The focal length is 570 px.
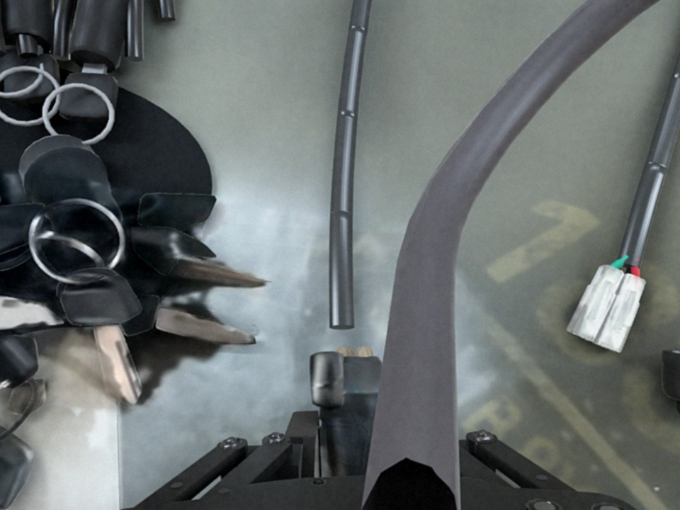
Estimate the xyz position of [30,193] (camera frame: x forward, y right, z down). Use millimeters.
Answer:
(195, -105, -21)

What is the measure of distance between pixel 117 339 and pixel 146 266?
3.0 cm

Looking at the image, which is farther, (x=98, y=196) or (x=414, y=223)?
(x=98, y=196)

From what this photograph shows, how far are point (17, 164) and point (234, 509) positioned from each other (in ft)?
0.576

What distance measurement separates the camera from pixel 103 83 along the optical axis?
0.683 ft

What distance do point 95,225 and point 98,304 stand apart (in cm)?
2.7

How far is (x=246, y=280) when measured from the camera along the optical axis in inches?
7.52

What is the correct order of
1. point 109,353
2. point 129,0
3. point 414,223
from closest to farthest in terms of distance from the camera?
point 414,223
point 109,353
point 129,0

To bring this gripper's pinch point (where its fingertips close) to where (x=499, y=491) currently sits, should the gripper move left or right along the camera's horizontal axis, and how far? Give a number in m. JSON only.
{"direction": "right", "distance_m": 0.023}

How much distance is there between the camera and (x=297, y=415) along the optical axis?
0.521 ft

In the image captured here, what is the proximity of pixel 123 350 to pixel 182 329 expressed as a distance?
2.0 cm

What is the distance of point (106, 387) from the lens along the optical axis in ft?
0.638

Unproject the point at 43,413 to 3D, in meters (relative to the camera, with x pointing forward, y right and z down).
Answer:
(0.198, -0.102, 0.055)

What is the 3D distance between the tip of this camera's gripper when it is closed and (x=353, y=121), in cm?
10.0

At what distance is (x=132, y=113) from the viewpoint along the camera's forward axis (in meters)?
0.218

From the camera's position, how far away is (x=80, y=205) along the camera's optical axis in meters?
0.180

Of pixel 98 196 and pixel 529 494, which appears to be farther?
pixel 98 196

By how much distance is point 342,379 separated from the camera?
152 millimetres

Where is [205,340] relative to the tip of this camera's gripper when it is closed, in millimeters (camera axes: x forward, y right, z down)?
(32, -50, -22)

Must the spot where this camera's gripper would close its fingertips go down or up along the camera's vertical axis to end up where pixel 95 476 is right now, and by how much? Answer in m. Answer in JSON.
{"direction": "down", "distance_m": 0.023}

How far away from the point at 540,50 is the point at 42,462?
0.211 meters

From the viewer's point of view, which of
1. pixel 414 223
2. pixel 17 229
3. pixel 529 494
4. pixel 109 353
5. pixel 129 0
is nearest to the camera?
pixel 414 223

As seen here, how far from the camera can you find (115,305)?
0.179 metres

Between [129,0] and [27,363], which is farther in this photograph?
[129,0]

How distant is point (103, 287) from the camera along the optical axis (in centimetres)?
17.6

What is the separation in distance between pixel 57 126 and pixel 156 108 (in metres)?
0.038

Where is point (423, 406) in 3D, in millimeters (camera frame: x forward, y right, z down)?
(19, 3, 5)
